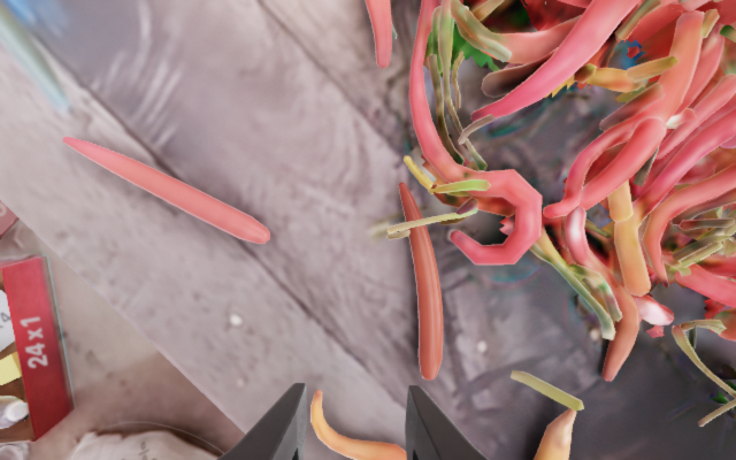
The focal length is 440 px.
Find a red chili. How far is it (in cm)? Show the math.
Pixel: (427, 336)
Endpoints: (421, 225), (434, 378)
Size in pixels = sqrt((434 - 421)^2 + (378 - 225)^2) = 154 px
Physical size: about 5.2 cm
Distance from the camera = focal length * physical size / size in pixels = 440 * 5.2 / 154 = 14.9 cm
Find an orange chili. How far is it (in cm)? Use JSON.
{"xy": [369, 451], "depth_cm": 15.5}
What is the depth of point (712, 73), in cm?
12.8
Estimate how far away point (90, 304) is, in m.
0.887
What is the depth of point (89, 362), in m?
0.903
